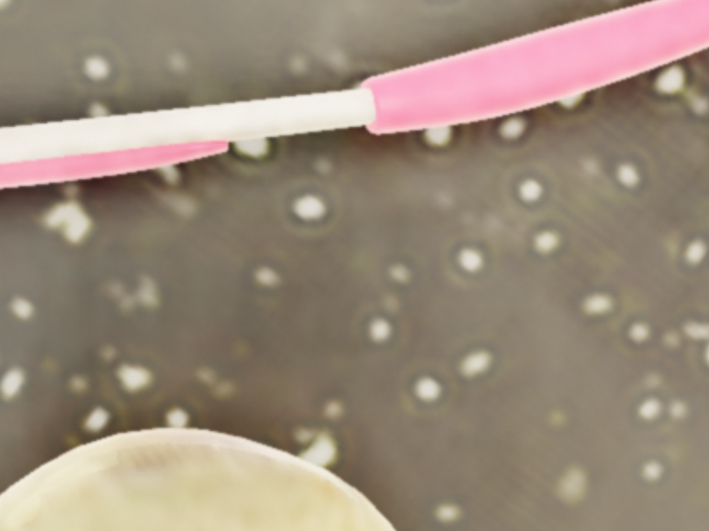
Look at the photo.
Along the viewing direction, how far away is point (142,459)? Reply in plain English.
It's roughly 199 mm from the lens.

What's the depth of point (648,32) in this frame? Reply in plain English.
The camera is 221 mm from point (648,32).

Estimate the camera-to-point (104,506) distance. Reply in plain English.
Roughly 191 mm from the viewpoint.

